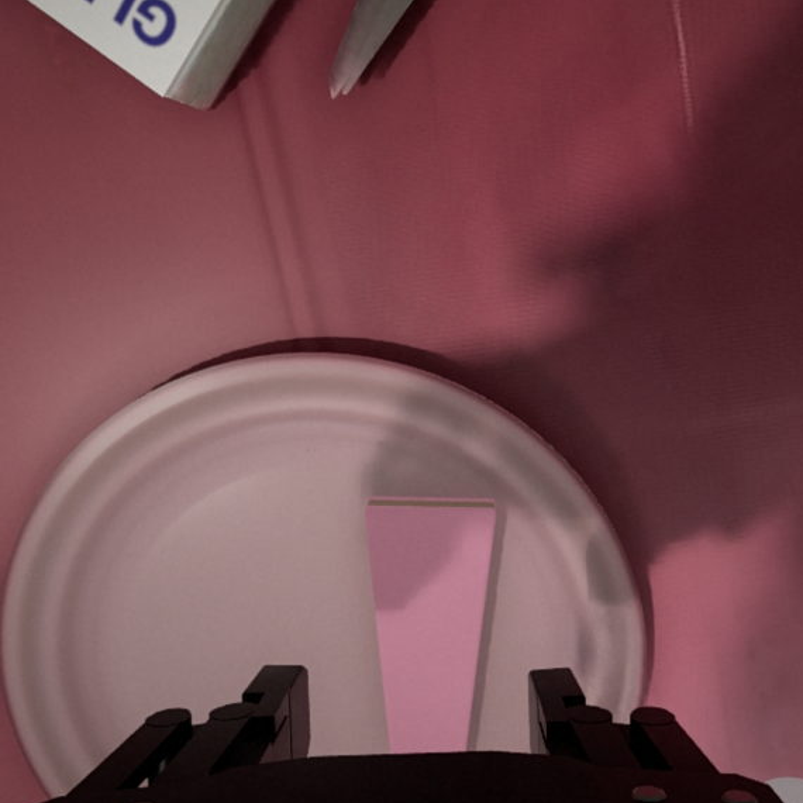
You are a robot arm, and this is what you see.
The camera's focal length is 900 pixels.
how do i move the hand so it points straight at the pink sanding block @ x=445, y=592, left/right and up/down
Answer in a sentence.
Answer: The lateral and vertical move bringing the gripper in line with the pink sanding block @ x=445, y=592 is 0.2 in to the right and 0.6 in up.
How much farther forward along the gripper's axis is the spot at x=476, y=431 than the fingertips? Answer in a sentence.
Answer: Moving straight along its axis, the tool tip reaches the level of the spot at x=476, y=431 after 1.2 in.
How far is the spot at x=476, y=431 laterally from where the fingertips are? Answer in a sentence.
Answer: With respect to the gripper tips, the lateral displacement of the spot at x=476, y=431 is 0.5 in to the right.
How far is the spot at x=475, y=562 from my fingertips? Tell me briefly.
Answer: Distance from the fingertips to the spot at x=475, y=562: 1.6 in.
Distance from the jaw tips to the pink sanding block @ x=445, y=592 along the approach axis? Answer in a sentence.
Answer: The approach-axis offset between the TCP and the pink sanding block @ x=445, y=592 is 1.4 in.
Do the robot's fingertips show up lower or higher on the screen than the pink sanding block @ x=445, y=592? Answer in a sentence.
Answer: In the camera image, the robot's fingertips appear lower than the pink sanding block @ x=445, y=592.
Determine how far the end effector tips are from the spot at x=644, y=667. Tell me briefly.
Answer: The spot at x=644, y=667 lies roughly 2.7 in from the fingertips.
